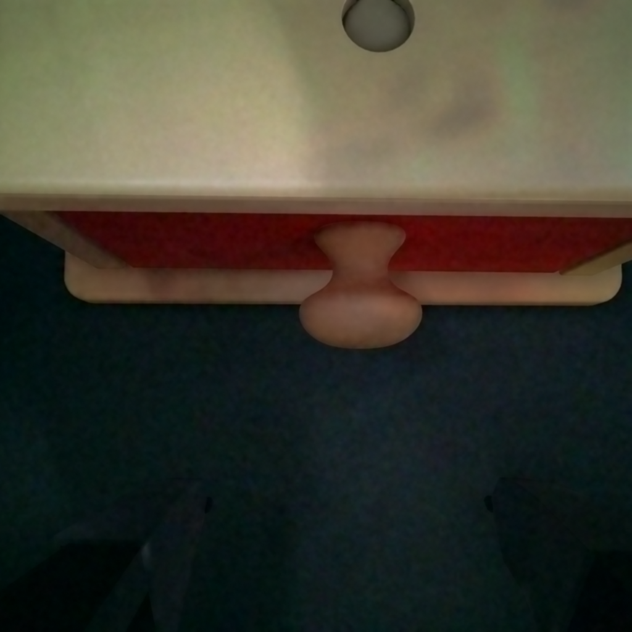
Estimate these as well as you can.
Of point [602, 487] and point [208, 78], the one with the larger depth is point [602, 487].
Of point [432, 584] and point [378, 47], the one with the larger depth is point [432, 584].
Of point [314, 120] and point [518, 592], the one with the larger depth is point [518, 592].
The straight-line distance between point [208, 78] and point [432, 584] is fifteen centimetres.
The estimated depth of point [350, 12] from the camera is eight centimetres.
